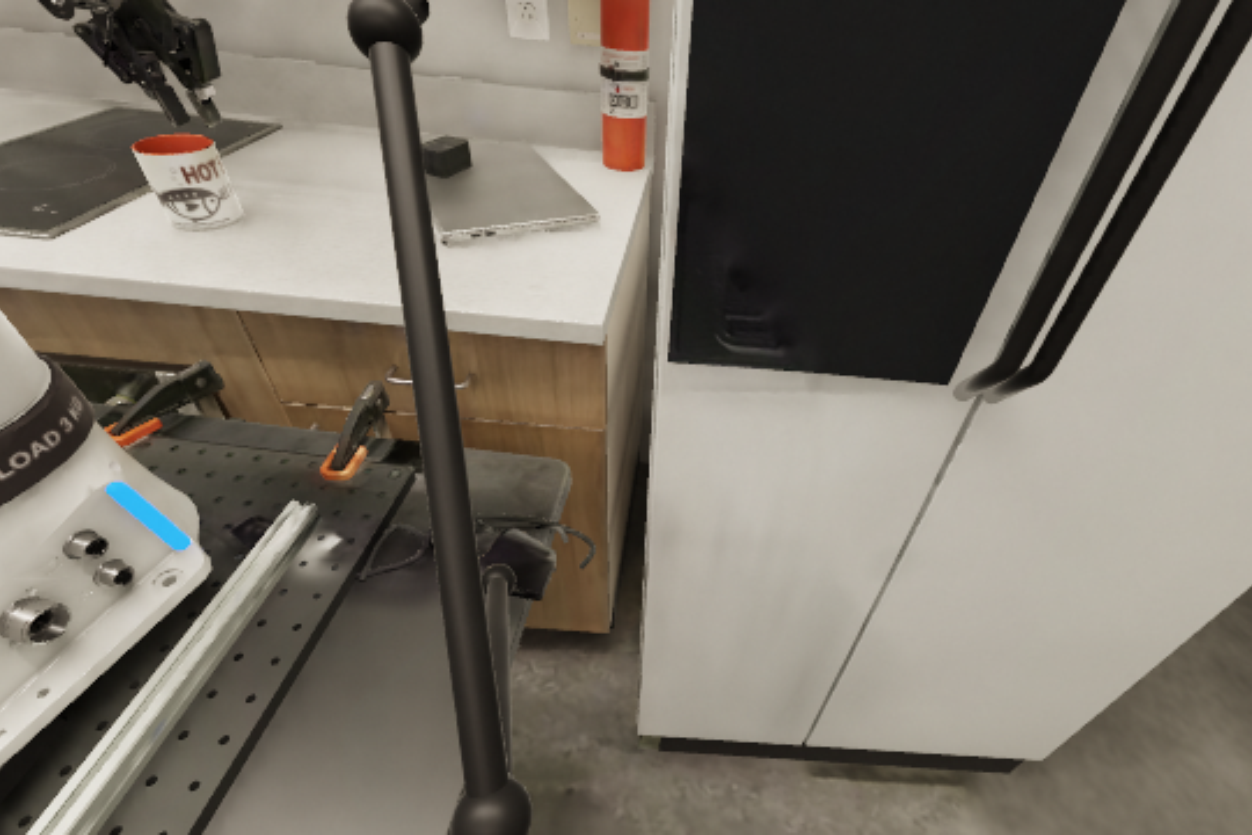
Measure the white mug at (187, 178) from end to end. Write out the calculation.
Physical span ≈ 12.7 cm
Edge pixels: (168, 134), (209, 229)
Apparent span = √((209 − 168)² + (229 − 134)²) = 103 px
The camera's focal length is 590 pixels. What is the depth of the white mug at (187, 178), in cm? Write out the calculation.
Distance = focal length × physical span / apparent span = 590 × 12.7 / 103 = 72.7 cm
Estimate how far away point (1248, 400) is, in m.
0.551
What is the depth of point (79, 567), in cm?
35.4
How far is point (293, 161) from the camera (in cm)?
98.4
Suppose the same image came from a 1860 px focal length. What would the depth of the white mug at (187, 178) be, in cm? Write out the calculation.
Distance = focal length × physical span / apparent span = 1860 × 12.7 / 103 = 229.3 cm
